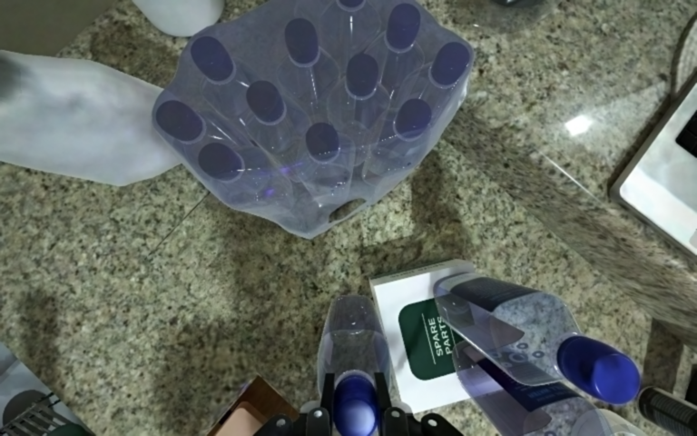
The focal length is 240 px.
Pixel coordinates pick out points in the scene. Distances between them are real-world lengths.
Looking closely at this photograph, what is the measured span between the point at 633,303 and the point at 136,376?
77.9 cm

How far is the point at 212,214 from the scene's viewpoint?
0.37 m

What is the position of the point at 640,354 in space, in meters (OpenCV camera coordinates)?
(0.461, 0.216, 0.372)

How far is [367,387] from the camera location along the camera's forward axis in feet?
0.51

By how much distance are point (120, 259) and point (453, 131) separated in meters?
0.55

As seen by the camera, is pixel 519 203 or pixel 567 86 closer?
pixel 567 86

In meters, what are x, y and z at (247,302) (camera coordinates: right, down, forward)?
(-0.156, 0.131, 0.362)

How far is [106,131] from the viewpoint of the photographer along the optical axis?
9.08 inches

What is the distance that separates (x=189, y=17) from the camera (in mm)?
367

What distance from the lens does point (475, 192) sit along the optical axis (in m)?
0.39

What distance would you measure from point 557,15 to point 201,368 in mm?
676

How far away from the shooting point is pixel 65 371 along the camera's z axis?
0.35 m

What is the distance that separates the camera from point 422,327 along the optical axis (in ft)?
0.99

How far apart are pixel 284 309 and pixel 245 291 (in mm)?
67

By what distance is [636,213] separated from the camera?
0.858 ft

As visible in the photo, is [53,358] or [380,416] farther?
[53,358]

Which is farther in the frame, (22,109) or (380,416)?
(22,109)

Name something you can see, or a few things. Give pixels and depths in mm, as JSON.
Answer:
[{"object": "water bottle", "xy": [509, 321], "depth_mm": 173}]
